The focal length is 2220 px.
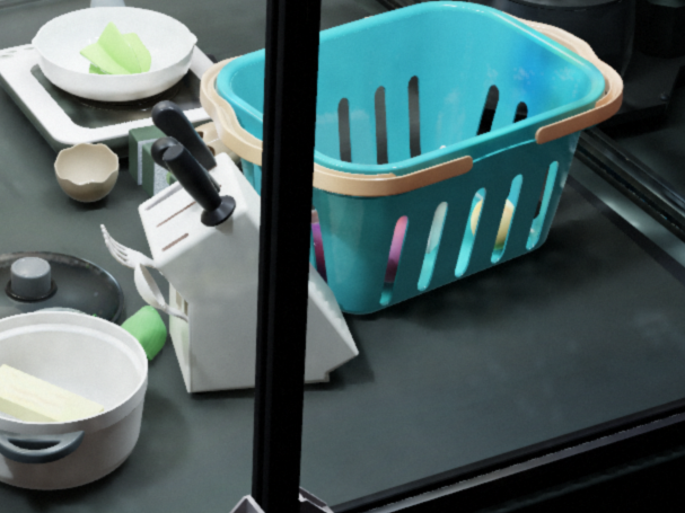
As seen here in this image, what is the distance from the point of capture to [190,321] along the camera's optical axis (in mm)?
1347

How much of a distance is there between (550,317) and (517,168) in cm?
10.2

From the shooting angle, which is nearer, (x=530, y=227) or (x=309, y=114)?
(x=309, y=114)

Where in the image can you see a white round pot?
(96, 344)

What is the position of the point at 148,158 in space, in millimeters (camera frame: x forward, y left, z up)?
(1567, 137, 69)

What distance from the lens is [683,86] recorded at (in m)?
1.772

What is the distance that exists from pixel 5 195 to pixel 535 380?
1.362 ft

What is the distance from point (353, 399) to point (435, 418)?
0.173 ft

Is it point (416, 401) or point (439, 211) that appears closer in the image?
point (416, 401)

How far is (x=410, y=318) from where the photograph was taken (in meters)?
1.468

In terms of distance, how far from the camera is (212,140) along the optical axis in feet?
5.200

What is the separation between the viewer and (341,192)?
1.365 m

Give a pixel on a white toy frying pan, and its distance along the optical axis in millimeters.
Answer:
[62, 70], 1606 millimeters

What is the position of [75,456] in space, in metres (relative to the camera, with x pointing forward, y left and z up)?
(1.271, 0.153, -0.114)

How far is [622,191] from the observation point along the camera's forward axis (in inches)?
63.81

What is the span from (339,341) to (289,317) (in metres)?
0.220

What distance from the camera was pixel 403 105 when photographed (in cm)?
158.4

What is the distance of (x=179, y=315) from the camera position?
4.414 ft

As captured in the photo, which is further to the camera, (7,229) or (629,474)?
(7,229)
